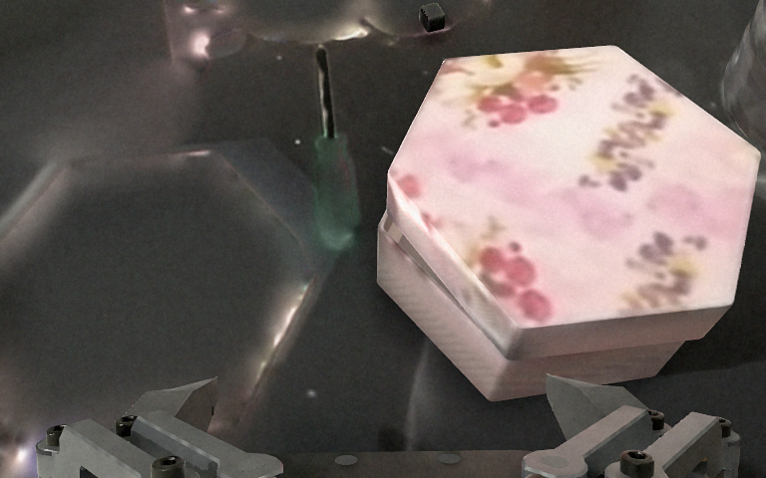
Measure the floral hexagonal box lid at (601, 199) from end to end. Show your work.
Physical span ≈ 14.4 cm
Edges: (389, 216), (754, 187)
Span in pixels = sqrt((754 - 389)^2 + (216 - 187)^2) = 366 px
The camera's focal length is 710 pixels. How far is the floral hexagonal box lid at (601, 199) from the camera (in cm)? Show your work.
Depth = focal length * physical span / span in pixels = 710 * 14.4 / 366 = 27.9 cm
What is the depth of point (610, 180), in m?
0.278
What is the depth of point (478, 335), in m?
0.273
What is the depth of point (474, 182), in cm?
27.6
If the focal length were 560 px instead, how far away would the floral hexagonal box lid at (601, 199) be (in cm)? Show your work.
Depth = focal length * physical span / span in pixels = 560 * 14.4 / 366 = 22.0 cm
